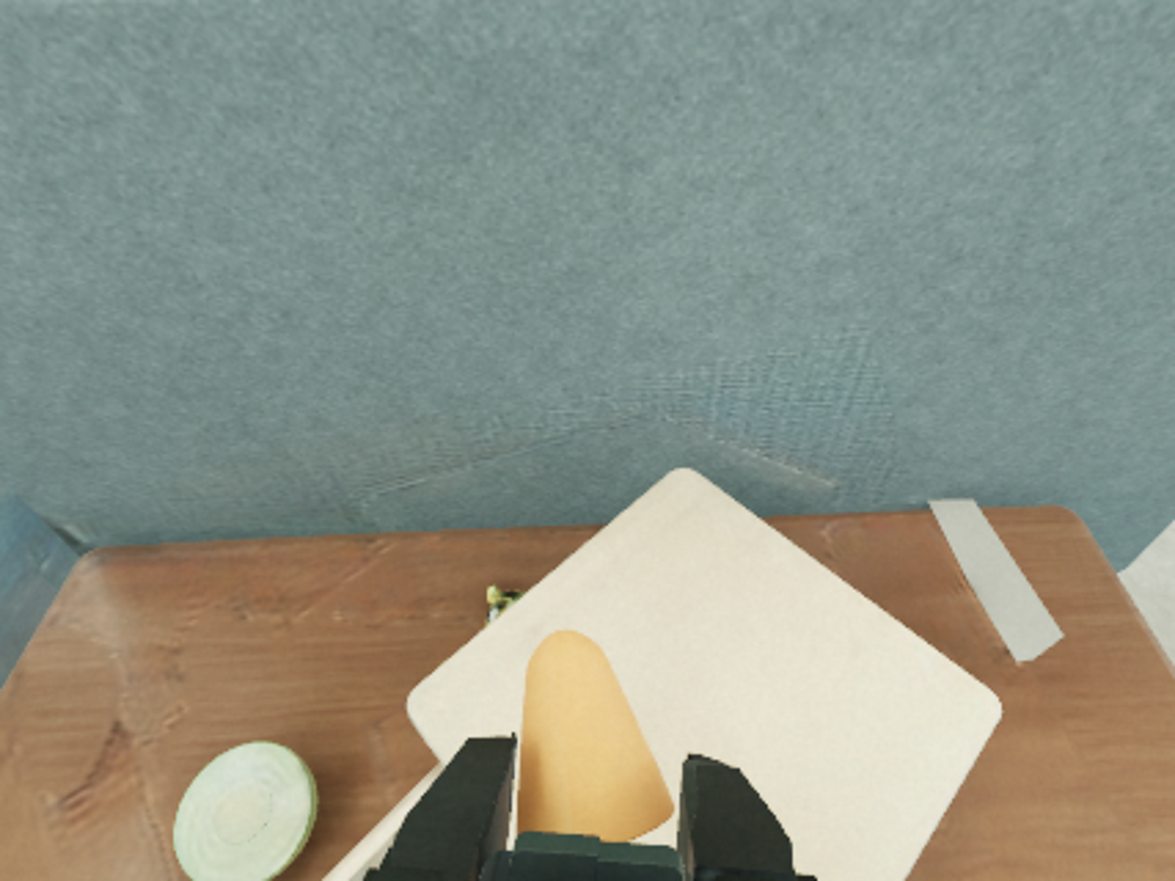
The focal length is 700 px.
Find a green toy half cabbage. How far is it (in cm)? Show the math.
Pixel: (224, 819)
Opposite edges: (200, 773), (291, 864)
Span in the image = sqrt((291 - 200)**2 + (864 - 773)**2) = 129 px
Real span ~ 5.2 cm
Depth = focal length * real span / span in the image = 700 * 5.2 / 129 = 28.2 cm
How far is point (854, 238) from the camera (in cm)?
29.0
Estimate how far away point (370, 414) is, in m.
0.354
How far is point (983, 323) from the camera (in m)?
0.326
